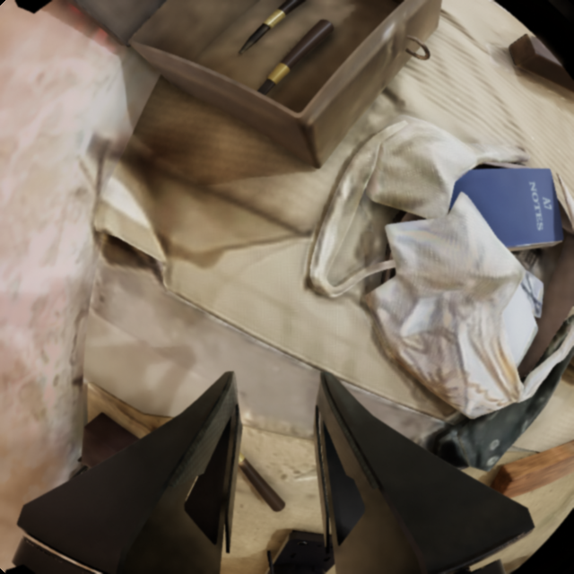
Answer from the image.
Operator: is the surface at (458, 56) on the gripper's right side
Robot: Yes.
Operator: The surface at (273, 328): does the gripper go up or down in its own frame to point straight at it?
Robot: down
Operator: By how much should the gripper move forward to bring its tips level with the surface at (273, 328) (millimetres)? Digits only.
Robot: 85
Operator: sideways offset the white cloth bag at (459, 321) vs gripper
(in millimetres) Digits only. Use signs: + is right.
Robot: +107
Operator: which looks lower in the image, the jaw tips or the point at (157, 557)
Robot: The point at (157, 557).
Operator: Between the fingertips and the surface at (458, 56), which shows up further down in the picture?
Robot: The fingertips.
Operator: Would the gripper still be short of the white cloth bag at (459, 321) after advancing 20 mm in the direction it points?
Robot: Yes.
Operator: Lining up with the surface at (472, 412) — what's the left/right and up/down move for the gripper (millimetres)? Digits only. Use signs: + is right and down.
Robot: [+145, +80]
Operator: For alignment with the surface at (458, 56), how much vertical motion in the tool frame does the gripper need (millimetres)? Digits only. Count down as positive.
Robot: -188
